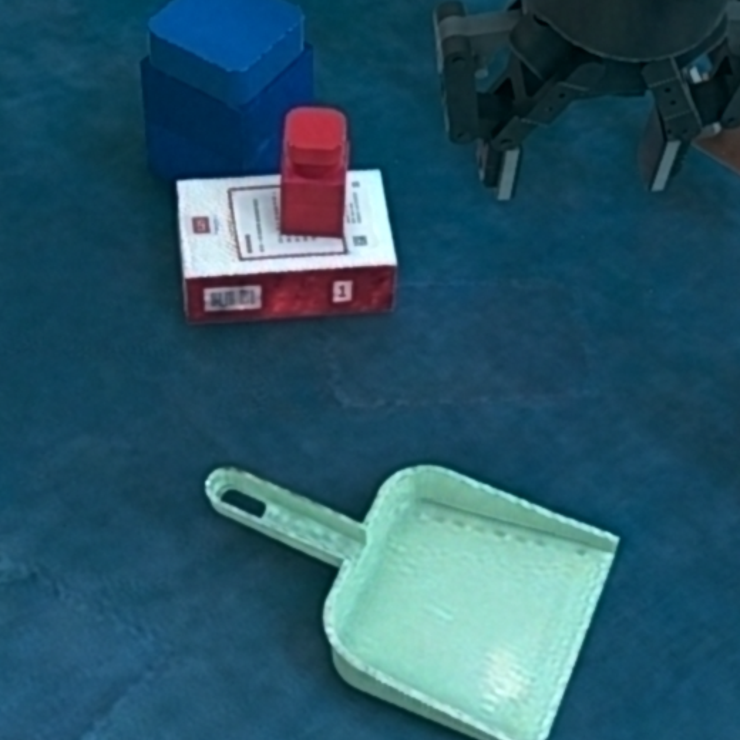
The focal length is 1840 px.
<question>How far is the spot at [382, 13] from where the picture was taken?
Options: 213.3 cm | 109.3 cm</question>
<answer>109.3 cm</answer>
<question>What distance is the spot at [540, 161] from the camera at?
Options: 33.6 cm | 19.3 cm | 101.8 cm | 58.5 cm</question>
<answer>101.8 cm</answer>
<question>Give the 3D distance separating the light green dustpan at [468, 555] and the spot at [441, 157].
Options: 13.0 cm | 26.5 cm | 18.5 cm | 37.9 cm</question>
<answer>26.5 cm</answer>
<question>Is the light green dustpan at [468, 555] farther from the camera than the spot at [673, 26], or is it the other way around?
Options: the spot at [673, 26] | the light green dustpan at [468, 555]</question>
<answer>the light green dustpan at [468, 555]</answer>
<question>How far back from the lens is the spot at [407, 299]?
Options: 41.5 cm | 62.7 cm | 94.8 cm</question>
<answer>94.8 cm</answer>
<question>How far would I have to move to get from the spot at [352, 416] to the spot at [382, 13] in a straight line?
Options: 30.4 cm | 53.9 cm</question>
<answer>30.4 cm</answer>
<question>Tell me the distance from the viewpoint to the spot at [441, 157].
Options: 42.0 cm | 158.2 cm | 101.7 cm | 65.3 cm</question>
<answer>101.7 cm</answer>
